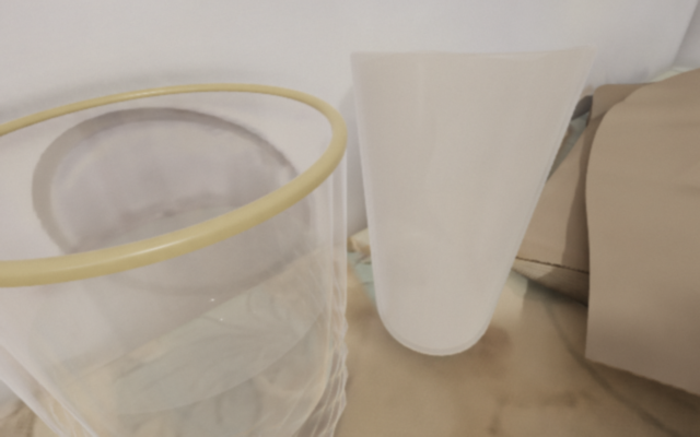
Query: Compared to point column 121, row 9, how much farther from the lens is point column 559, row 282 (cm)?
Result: 5.7
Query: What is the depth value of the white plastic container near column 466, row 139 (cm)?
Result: 9.1
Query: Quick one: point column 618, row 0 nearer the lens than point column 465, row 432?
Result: no
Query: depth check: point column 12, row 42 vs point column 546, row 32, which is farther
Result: point column 546, row 32
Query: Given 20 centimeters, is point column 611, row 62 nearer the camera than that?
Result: no
